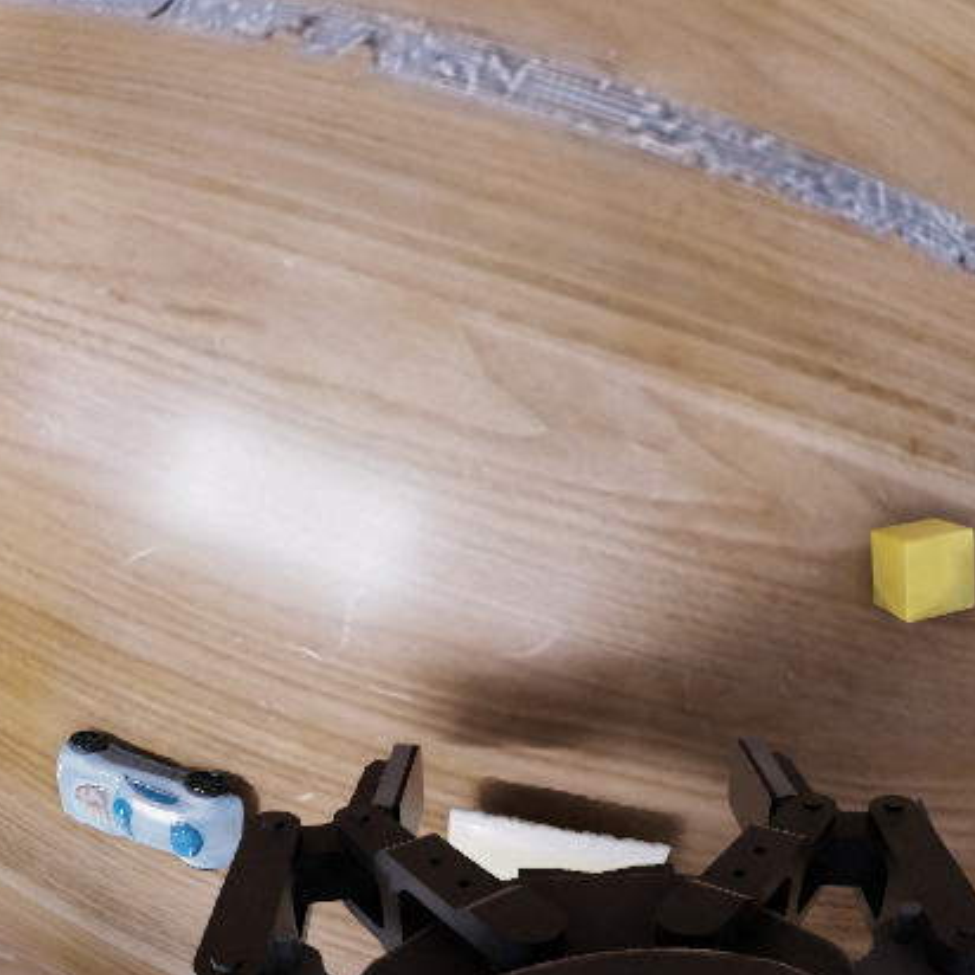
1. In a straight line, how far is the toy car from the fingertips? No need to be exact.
about 0.14m
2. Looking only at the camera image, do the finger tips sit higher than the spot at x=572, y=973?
yes
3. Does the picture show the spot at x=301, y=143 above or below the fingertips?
above
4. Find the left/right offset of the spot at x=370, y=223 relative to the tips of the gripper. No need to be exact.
left by 0.06m
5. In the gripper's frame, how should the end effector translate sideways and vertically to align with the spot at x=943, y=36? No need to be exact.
right by 0.14m, up by 0.23m
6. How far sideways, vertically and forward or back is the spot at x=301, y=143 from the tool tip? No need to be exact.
left by 0.09m, up by 0.18m, forward by 0.03m
